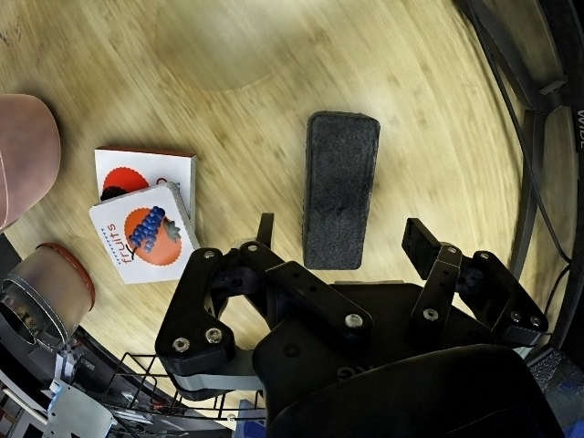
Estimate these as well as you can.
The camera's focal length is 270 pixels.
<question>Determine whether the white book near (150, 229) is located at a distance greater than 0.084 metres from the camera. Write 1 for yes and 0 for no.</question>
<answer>1</answer>
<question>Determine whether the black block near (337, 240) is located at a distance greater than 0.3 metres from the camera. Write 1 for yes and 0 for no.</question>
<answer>0</answer>
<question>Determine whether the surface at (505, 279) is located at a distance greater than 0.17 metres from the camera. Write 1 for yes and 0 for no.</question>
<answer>0</answer>
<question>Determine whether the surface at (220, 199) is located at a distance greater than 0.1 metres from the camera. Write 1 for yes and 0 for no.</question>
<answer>1</answer>
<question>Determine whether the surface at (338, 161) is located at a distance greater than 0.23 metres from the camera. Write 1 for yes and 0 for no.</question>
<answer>0</answer>
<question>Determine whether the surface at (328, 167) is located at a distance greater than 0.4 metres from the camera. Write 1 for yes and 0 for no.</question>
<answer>0</answer>
